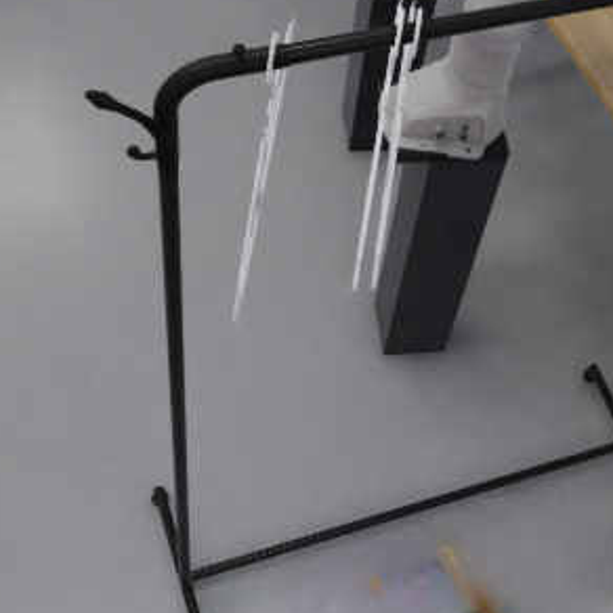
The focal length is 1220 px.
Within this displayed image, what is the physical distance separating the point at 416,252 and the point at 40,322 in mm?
857

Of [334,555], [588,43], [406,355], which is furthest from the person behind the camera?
[406,355]

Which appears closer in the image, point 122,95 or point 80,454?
point 80,454

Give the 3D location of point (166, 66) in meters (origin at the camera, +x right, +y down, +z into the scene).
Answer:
(-0.348, -0.605, 3.099)

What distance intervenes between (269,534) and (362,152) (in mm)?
1018

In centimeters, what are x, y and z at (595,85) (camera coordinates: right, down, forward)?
(53.7, -41.4, 222.1)

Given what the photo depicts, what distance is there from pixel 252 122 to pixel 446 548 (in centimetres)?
117.5

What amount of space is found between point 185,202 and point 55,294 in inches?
14.79

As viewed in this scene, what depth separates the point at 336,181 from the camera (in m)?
2.942

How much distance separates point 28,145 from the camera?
2.933 m

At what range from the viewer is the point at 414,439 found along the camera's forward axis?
258.5 cm

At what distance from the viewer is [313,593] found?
2.394 meters

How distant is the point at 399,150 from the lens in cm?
206.4

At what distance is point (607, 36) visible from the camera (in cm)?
227.3

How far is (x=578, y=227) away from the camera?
2.919 m

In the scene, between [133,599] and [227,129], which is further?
[227,129]

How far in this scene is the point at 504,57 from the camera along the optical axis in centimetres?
191.6
